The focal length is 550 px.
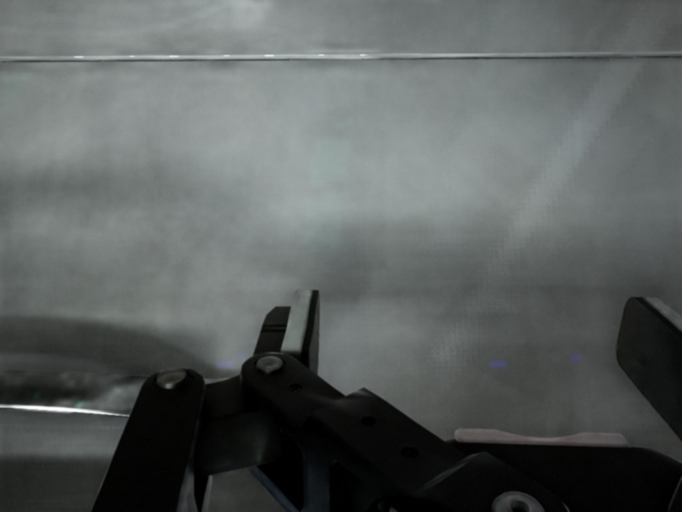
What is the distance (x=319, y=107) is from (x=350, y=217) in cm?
5.5

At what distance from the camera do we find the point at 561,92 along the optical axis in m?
0.235

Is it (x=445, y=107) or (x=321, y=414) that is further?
(x=445, y=107)

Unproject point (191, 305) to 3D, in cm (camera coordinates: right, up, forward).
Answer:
(-5.5, -1.8, 20.2)

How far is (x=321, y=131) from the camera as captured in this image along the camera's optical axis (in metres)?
0.231

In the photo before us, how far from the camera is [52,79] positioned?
0.246 meters

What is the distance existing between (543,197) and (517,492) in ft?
0.541

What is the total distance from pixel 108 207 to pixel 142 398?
0.453 feet

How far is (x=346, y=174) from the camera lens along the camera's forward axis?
0.222 metres

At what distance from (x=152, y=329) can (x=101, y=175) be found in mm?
71

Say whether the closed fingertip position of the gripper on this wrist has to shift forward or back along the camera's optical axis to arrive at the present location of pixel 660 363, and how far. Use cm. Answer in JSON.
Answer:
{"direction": "back", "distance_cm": 3.4}

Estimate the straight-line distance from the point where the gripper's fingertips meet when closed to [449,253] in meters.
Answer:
0.041

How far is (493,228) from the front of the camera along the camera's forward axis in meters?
0.211

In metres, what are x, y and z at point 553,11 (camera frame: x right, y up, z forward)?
(0.096, 0.111, 0.252)

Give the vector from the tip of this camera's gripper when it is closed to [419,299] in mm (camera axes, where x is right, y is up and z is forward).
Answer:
(-8, -1, 31)

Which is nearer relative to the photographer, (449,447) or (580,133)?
(449,447)

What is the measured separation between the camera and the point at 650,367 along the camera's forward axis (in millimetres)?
140

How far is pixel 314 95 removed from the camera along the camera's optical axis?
0.238 m

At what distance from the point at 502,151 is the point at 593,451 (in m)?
0.153

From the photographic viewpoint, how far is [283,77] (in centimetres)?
24.2

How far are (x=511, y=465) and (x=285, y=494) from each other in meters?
0.044

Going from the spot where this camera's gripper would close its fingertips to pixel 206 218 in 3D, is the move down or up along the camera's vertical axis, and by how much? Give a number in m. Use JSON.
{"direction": "up", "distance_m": 0.029}

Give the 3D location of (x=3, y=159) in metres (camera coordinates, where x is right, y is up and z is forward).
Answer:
(-0.140, 0.040, 0.229)

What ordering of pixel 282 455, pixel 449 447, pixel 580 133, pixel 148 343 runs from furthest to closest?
1. pixel 580 133
2. pixel 148 343
3. pixel 282 455
4. pixel 449 447

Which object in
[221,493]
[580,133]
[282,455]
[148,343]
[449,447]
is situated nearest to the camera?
[449,447]

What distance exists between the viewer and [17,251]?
21.3 centimetres

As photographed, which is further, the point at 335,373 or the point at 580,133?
the point at 580,133
